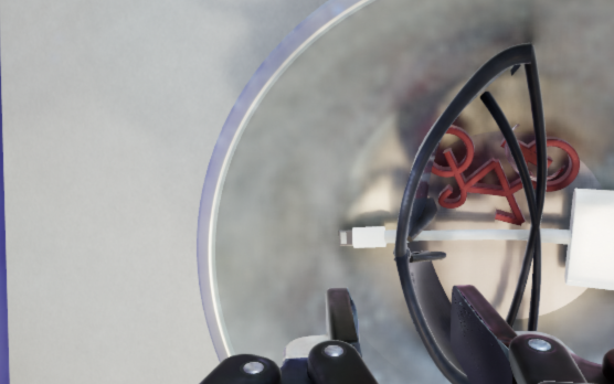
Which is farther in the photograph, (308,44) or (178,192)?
(178,192)

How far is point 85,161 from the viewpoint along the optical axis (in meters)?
0.285

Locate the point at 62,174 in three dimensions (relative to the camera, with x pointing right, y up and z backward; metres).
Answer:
(-0.137, 0.010, -0.293)

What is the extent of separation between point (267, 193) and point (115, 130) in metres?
0.117

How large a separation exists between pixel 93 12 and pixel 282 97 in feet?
0.480

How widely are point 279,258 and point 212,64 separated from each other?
9.9 cm

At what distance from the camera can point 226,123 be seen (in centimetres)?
16.6

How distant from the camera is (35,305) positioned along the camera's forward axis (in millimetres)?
324

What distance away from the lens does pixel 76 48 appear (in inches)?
10.65

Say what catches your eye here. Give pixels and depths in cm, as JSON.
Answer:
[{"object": "red bicycle key fob", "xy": [489, 189], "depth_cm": 21.0}, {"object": "black folded wraparound sunglasses", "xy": [414, 270], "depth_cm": 21.2}, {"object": "white video adapter", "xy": [605, 234], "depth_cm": 19.2}]

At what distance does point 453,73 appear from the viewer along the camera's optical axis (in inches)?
7.84

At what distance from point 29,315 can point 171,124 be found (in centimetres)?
16.6

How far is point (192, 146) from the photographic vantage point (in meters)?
0.260

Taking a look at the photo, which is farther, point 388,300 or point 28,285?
point 28,285

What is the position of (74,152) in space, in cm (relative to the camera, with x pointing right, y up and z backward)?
(-12.7, 2.1, -28.7)

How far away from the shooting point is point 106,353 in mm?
313

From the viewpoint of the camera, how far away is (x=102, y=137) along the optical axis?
0.278 meters

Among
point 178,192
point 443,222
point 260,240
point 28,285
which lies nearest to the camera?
point 260,240
